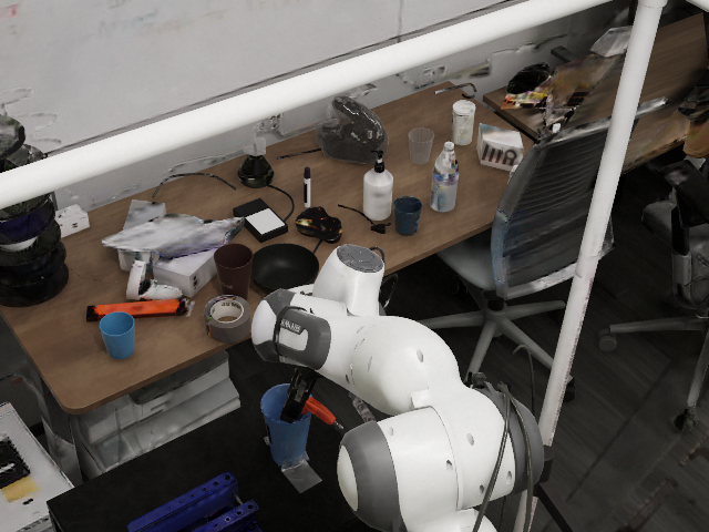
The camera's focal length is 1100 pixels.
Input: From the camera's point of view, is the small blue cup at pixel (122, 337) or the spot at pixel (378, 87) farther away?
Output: Farther: the spot at pixel (378, 87)
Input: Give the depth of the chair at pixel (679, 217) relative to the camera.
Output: About 3.01m from the camera.
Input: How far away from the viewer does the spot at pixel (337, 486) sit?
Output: It's roughly 1.90m from the lens.
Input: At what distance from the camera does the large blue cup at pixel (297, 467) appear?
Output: Its depth is about 1.92m.
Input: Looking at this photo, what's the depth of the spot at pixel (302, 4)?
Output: Its depth is about 2.92m.
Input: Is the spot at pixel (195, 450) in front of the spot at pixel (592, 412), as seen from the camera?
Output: Yes
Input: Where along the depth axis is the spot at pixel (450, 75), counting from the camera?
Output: I'd estimate 3.42m.
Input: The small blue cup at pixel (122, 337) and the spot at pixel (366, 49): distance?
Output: About 1.21m.
